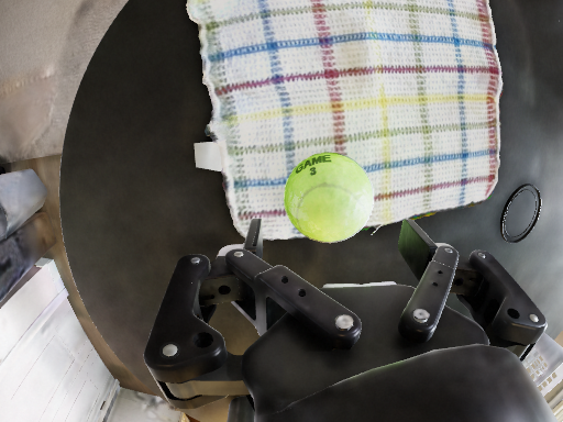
- the tennis ball grip opening: 64mm
- greater camera distance (the black round lid, the tennis ball): the black round lid
- Euclidean distance the tennis ball at pixel (323, 206) to the black round lid at pixel (512, 222): 277mm
